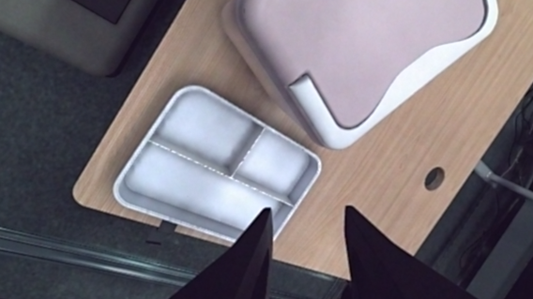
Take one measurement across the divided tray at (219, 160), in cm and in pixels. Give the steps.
Physical size ≈ 22.0 cm
Edge pixels: (145, 135), (287, 220)
Size in the image = √((287 − 145)² + (220 − 135)²) = 165 px
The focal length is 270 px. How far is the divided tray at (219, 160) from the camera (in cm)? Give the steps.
Distance from the camera = focal length × physical size ÷ size in the image = 270 × 22.0 ÷ 165 = 36.0 cm
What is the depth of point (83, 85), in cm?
79.9
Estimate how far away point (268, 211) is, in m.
0.102
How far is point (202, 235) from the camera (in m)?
0.379
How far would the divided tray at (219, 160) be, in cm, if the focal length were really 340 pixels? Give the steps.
Distance from the camera = focal length × physical size ÷ size in the image = 340 × 22.0 ÷ 165 = 45.3 cm
